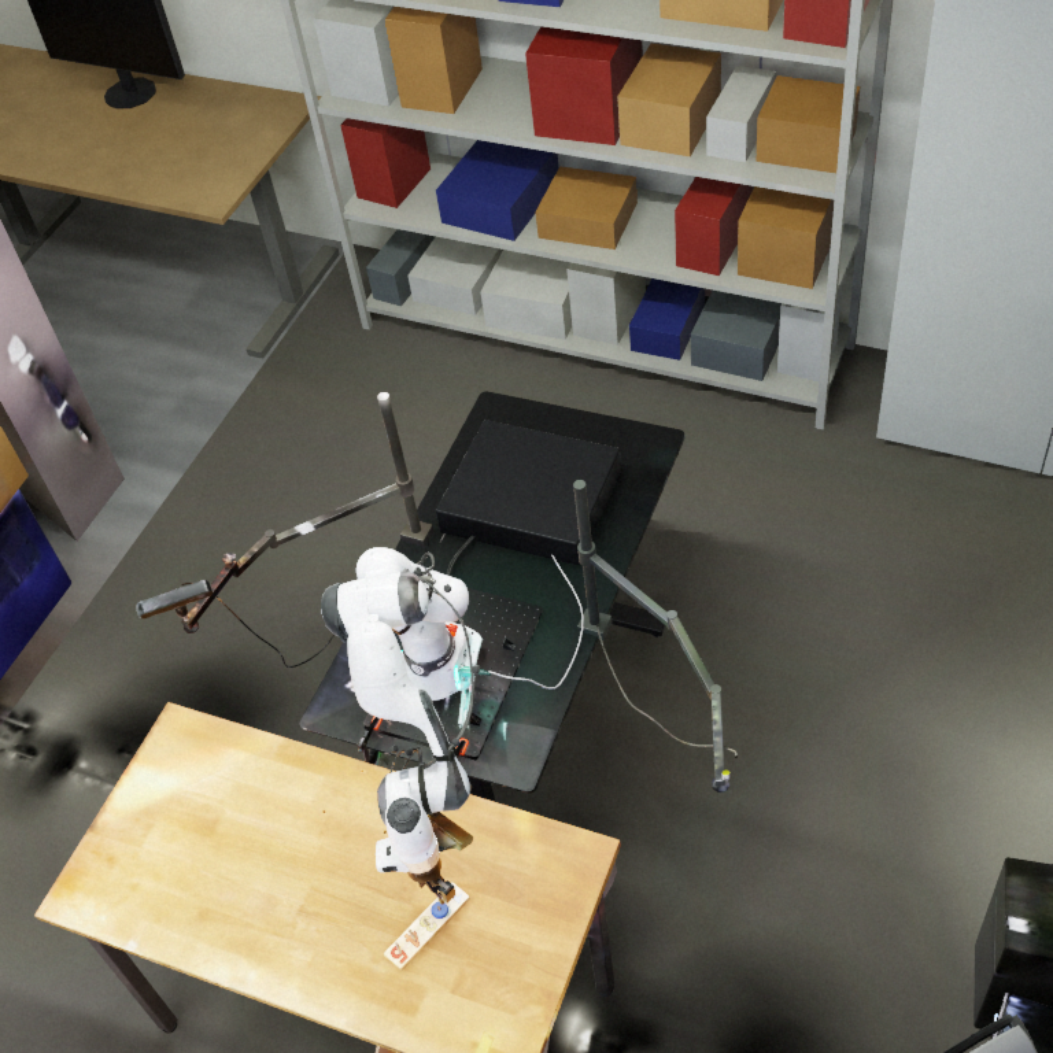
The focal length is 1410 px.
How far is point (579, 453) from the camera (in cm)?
381.3
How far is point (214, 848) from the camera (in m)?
3.268
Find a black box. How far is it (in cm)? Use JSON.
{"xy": [503, 461], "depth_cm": 382.1}
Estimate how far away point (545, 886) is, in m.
3.127
